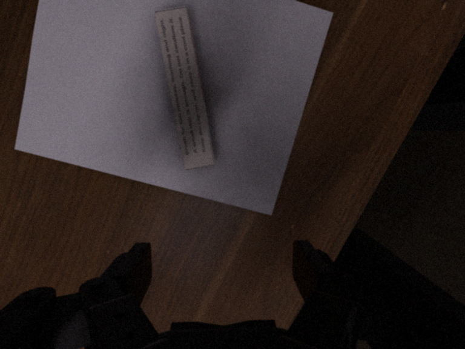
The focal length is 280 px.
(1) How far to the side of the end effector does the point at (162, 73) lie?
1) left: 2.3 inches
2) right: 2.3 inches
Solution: 1)
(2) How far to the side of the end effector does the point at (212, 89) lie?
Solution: left: 0.4 inches
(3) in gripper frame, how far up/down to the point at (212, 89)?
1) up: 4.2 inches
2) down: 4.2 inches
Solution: 1)
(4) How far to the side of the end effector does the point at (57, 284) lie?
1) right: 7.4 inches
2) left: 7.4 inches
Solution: 2)
